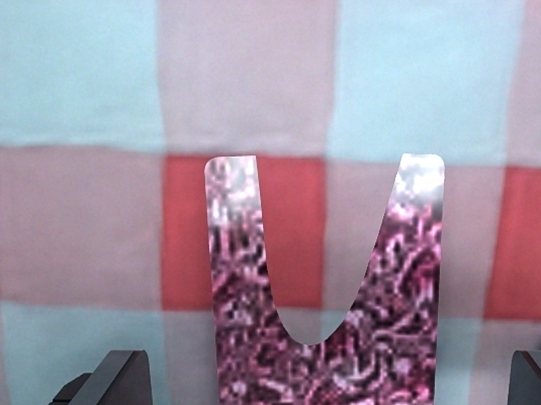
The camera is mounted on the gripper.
What's the left/right, up/down, in/out move that gets the jaws onto the spot at [419, 185]?
(A) 0.021 m to the left / 0.042 m up / 0.018 m forward
(B) 0.021 m to the right / 0.042 m down / 0.018 m forward
(C) 0.021 m to the right / 0.042 m up / 0.018 m forward
(D) 0.021 m to the left / 0.042 m down / 0.018 m forward
(C) 0.021 m to the right / 0.042 m up / 0.018 m forward
By how much, and which way, is the spot at [424, 361] off to the side of the gripper?
(A) 0.025 m to the right
(B) 0.025 m to the left
(A) 0.025 m to the right
how far from the spot at [506, 346] are the gripper tips right now
(A) 0.011 m
(B) 0.107 m
(C) 0.050 m
(D) 0.024 m
(C) 0.050 m
Estimate how much forward motion is left before the fingertips draw even with the spot at [424, 361].
0.017 m
